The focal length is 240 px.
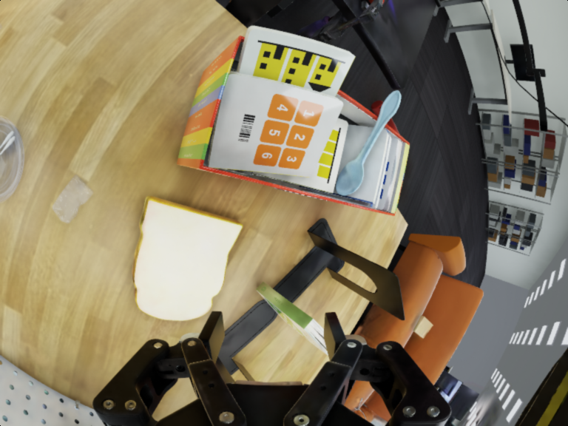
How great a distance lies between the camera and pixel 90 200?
0.185 metres

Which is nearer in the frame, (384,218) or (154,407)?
(154,407)

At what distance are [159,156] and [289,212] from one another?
0.180 metres

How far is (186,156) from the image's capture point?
194mm

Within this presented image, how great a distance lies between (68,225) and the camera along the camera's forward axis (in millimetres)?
175

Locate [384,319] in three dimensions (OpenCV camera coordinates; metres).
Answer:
(0.720, 0.757, 1.528)

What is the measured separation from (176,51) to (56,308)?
30.9 centimetres

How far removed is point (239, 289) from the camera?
0.307 meters

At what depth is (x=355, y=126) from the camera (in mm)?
278

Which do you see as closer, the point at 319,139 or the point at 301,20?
the point at 319,139

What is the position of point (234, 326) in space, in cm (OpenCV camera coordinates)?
(-6.9, 15.9, 31.2)

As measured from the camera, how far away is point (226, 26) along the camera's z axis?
218mm

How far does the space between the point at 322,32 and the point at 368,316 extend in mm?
1765

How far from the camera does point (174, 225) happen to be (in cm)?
22.6

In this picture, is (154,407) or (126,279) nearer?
(154,407)

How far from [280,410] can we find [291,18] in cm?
140.8

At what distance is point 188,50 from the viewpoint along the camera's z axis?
0.205 meters
